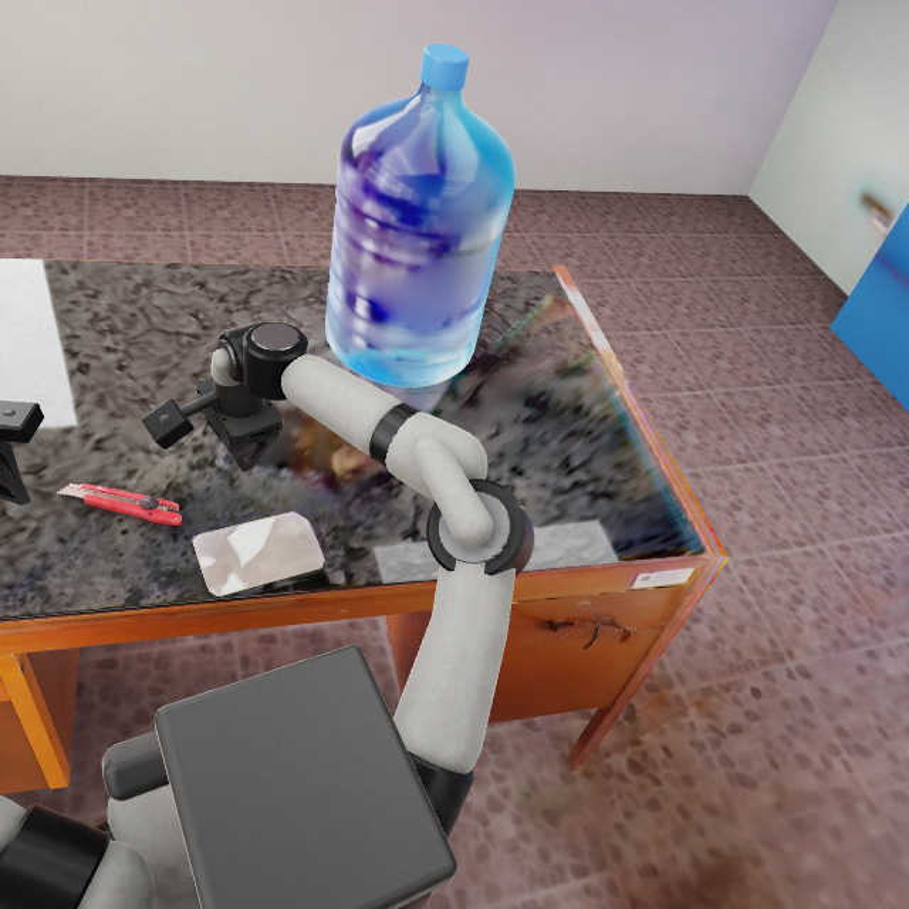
Prompt: What distance separates the brown desk drawer near (628,612) from the camera? [mm]
Response: Roughly 1252 mm.

Prompt: What's the span of the big blue water bottle near (406,213) along its longest direction? [mm]
Response: Around 441 mm, longest side.

Prompt: Would you mind estimating how wide the big blue water bottle near (406,213) is? [mm]
Response: About 248 mm across.

Prompt: Work out how far the flat rectangular card near (253,563) is from the camera's viewpoint. [mm]
Response: Depth: 1028 mm.

Prompt: How long does the flat rectangular card near (253,563) measure from end to end? [mm]
Response: About 152 mm.

